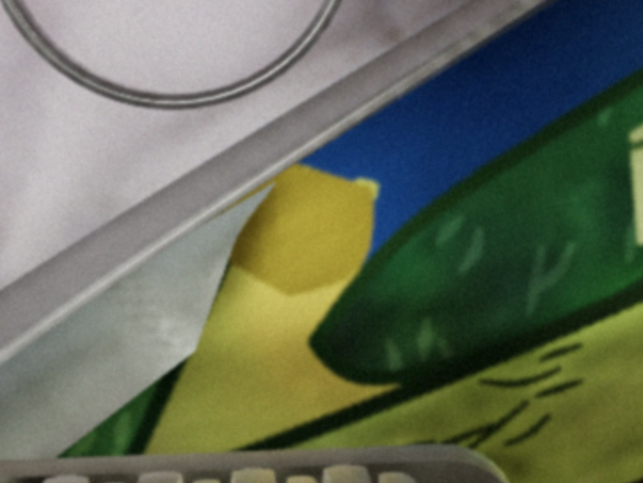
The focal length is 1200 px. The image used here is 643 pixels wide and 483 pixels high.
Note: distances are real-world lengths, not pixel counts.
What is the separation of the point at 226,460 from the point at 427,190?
53 millimetres

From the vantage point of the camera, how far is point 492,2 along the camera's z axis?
12.9 cm

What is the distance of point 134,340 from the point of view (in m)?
0.13

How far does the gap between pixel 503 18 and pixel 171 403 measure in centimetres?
6.9

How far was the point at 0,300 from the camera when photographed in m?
0.15

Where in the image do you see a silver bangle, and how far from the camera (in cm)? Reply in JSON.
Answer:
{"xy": [80, 77], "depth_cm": 14.9}

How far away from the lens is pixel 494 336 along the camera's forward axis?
0.16 m

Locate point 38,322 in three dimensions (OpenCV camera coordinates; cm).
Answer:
(-2.9, 0.8, 12.3)

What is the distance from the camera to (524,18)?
14.9cm

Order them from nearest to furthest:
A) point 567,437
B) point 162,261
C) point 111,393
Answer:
point 111,393 < point 162,261 < point 567,437

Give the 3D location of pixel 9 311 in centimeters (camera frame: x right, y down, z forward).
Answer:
(-3.6, 0.8, 14.0)

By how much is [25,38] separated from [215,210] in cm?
4.3

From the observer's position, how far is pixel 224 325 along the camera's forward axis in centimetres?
15.2

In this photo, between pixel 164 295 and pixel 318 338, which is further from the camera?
pixel 318 338

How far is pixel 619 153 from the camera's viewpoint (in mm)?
151

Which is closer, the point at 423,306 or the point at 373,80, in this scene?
the point at 373,80

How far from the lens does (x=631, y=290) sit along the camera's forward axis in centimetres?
15.8

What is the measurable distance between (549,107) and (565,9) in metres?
0.01
